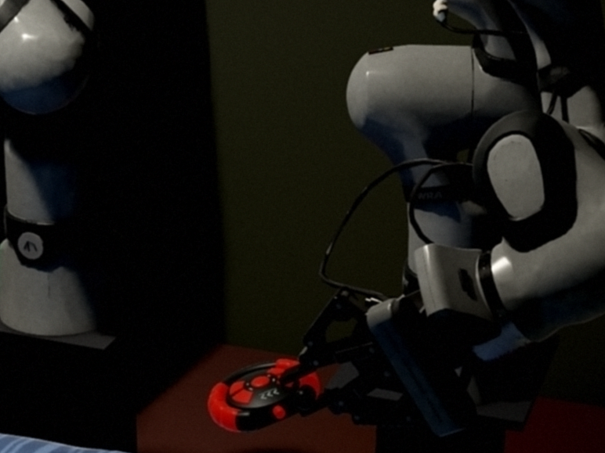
what is distance of point (114, 426) to the camera
Tell me briefly.
Its depth is about 1.90 m.
Are the camera and point (428, 109) separated by more than 3 m? Write 1 for yes and 0 for no.
0
I'd like the distance from the camera to point (425, 0). Tell me briefly.
Close to 2.41 m.
Is point (290, 159) nearer to the point the photo was taken from than point (142, 215)? Write 1 for yes and 0 for no.
0
So how far away from us is point (125, 45) in this picture? Tell me briefly.
It's 2.29 m away.
What's the depth of point (315, 431) in this frame? Tell me briefly.
Somewhere near 2.46 m.
